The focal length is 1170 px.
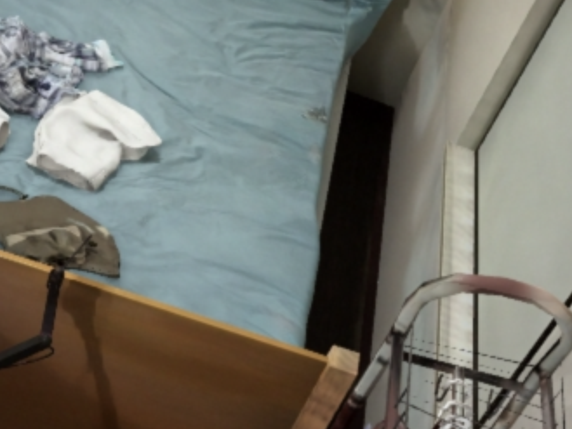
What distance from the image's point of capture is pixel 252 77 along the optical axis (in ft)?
11.277

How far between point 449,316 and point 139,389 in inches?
33.89

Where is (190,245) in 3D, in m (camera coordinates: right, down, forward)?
(-0.230, 0.076, 2.857)

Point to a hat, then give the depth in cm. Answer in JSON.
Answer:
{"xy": [59, 233], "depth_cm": 267.2}

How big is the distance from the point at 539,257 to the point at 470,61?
1.186m

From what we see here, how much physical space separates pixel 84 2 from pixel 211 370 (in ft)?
4.325

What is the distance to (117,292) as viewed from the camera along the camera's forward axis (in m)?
2.470

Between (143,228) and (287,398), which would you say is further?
(143,228)

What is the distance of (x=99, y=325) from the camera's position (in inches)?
99.96

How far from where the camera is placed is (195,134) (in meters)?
3.168

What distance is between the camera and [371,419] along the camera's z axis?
11.515 feet

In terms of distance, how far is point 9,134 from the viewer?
9.608 feet

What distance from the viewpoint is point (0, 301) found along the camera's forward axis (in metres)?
2.530

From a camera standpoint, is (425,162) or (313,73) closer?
(313,73)

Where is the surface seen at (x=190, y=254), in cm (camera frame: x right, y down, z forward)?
(-22.8, 9.6, 283.5)

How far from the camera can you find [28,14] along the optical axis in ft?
10.845

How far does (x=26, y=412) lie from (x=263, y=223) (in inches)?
28.91
